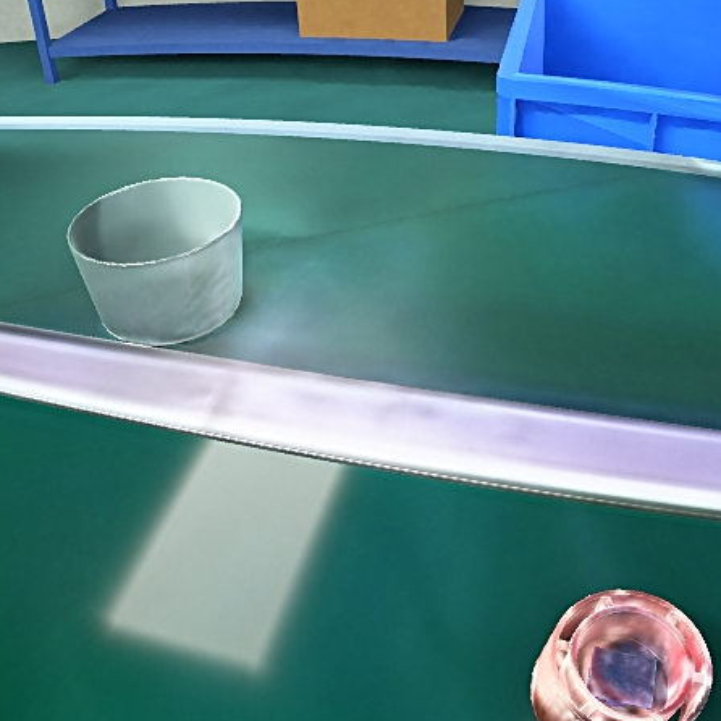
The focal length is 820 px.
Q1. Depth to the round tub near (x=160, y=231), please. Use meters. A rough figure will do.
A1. Its depth is about 0.46 m.

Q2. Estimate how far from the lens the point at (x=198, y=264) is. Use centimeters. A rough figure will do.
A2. The camera is 39 cm from the point at (x=198, y=264).

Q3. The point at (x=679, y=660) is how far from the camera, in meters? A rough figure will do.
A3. Its depth is about 0.24 m.

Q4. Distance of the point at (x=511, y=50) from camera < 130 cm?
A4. yes

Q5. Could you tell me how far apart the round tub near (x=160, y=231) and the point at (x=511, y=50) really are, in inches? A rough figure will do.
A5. approx 13 in

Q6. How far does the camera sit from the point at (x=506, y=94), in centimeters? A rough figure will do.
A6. Approximately 59 cm.

